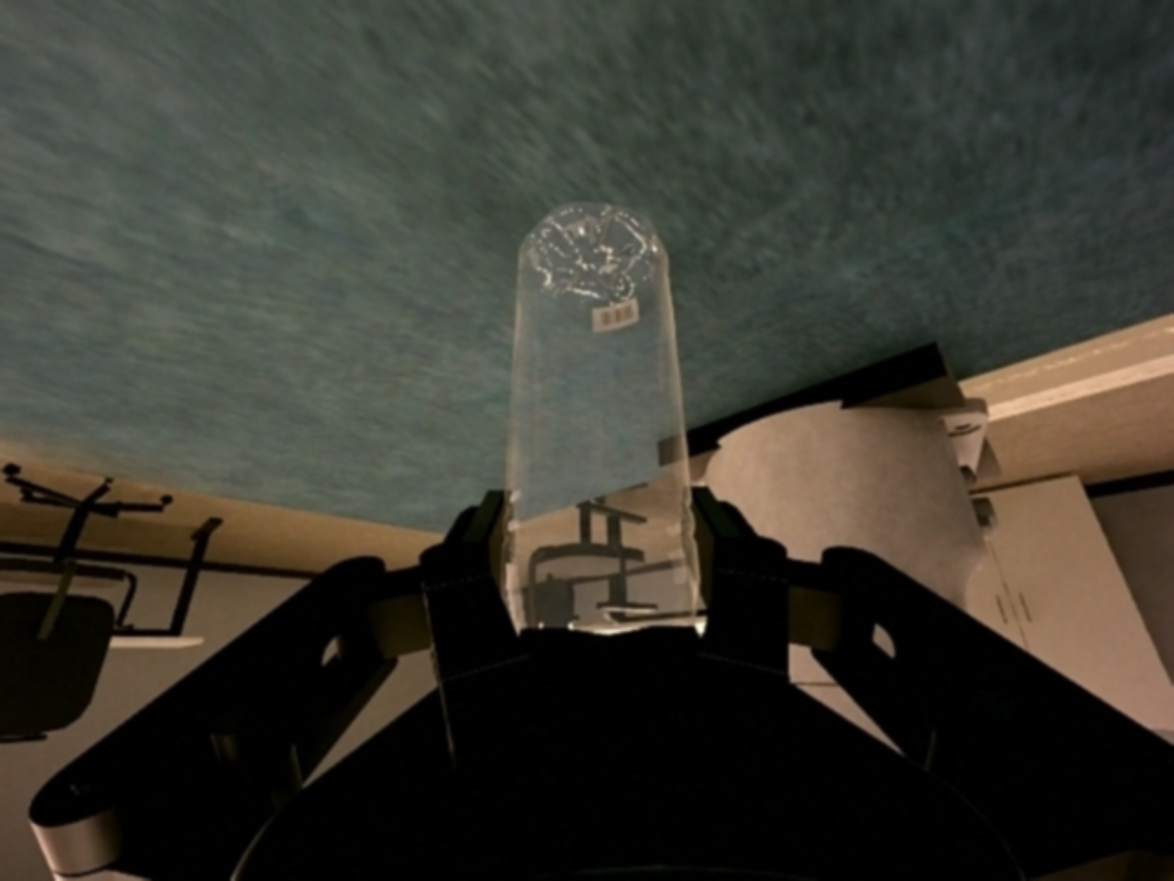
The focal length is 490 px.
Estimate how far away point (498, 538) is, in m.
0.129
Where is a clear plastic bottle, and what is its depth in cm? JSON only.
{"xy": [615, 459], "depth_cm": 12.4}
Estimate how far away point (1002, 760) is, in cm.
6.7
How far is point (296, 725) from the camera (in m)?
0.081
